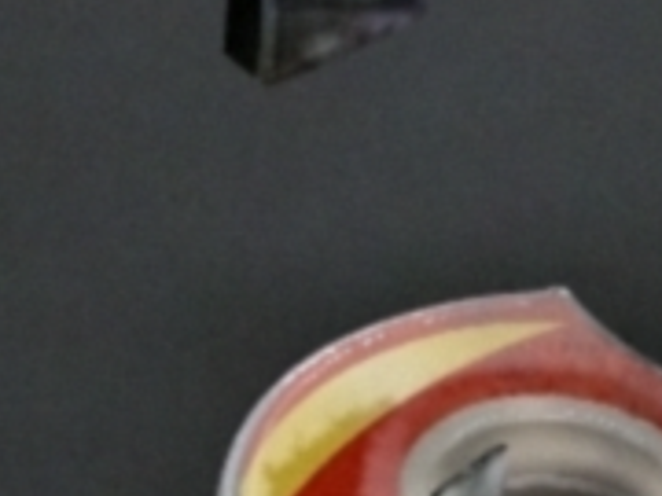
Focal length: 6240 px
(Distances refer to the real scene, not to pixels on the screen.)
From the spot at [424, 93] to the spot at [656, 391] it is 76 mm.
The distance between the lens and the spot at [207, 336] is 651 mm.
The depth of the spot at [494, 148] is 676 mm.
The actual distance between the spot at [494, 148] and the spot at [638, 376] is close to 63 mm.
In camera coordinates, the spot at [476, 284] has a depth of 659 mm.
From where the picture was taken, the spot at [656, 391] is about 618 mm away.
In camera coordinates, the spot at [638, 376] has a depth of 619 mm.
